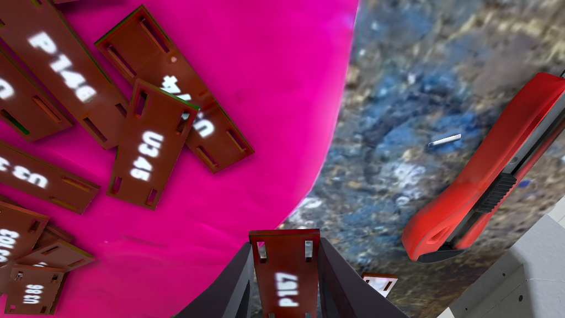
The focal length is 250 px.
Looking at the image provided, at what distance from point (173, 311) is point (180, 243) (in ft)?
0.324

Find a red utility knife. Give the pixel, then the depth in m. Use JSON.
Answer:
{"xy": [480, 190], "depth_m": 0.141}

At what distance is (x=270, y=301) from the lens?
0.420 ft

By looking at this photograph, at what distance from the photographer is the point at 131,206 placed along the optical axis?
163 mm

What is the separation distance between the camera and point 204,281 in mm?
210

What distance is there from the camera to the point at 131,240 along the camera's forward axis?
7.11 inches

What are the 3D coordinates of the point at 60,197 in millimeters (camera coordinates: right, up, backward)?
(-132, -23, -151)

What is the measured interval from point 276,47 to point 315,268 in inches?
3.91

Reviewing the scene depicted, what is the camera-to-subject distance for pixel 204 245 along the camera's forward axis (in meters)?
0.185

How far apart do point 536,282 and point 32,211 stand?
0.525 meters

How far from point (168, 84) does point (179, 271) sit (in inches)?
6.00

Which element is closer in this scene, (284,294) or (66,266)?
(284,294)

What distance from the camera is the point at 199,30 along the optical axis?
0.109 meters

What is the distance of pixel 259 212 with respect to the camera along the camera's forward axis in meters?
0.168

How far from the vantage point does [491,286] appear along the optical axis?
0.400 metres

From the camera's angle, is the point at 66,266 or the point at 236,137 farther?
the point at 66,266

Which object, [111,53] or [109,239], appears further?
[109,239]

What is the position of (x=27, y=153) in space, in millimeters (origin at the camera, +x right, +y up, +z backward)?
(-135, 3, -135)
